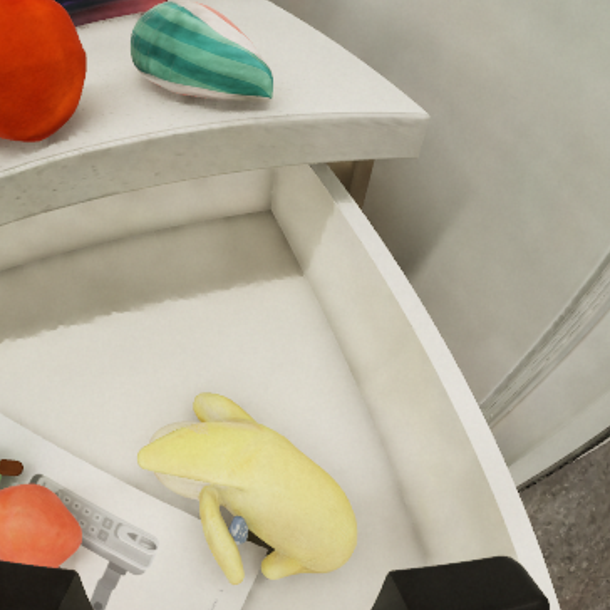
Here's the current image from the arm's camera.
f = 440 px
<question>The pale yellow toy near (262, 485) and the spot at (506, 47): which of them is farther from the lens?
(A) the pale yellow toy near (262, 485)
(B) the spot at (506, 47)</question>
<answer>B</answer>
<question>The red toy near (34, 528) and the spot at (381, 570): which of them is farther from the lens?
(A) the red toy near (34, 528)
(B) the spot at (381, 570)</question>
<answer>B</answer>
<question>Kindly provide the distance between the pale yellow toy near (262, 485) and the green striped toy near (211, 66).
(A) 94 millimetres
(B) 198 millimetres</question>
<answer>B</answer>
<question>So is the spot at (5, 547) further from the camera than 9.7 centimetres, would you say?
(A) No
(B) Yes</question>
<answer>B</answer>
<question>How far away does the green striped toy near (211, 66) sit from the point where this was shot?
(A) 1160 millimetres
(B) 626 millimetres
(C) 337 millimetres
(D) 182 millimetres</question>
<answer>D</answer>
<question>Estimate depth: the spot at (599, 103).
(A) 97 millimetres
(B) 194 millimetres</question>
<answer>B</answer>
